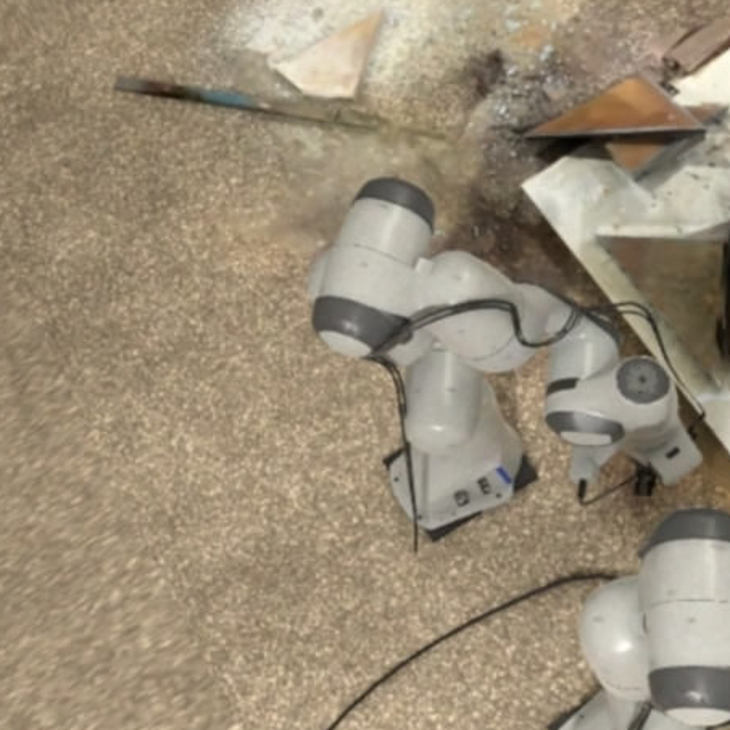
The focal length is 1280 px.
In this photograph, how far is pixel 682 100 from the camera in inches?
89.32

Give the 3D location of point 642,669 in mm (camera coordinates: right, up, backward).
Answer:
(291, -319, -1316)

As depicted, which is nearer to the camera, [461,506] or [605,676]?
[605,676]

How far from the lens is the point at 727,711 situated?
1.19 metres

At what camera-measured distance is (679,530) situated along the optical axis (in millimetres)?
1258

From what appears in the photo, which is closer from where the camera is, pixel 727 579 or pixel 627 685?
pixel 727 579

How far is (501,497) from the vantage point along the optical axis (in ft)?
6.75

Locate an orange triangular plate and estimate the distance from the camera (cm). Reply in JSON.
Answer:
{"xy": [598, 113], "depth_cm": 231.0}

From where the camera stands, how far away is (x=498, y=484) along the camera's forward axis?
80.95 inches

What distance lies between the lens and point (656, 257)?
2173mm

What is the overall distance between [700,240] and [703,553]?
3.402 feet

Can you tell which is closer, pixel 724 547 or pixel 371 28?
pixel 724 547

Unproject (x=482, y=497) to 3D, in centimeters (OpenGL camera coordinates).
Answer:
(19.1, -21.4, -206.3)

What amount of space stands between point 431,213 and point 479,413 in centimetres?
36.5

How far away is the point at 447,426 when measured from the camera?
5.679ft

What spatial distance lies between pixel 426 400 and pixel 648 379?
30.0 centimetres

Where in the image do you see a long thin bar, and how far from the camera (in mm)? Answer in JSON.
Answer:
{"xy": [329, 118], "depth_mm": 2481}

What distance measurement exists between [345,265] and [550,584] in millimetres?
743

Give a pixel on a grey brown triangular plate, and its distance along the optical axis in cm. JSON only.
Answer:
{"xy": [684, 282], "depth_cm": 213.9}

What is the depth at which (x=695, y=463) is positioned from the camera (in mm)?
1750
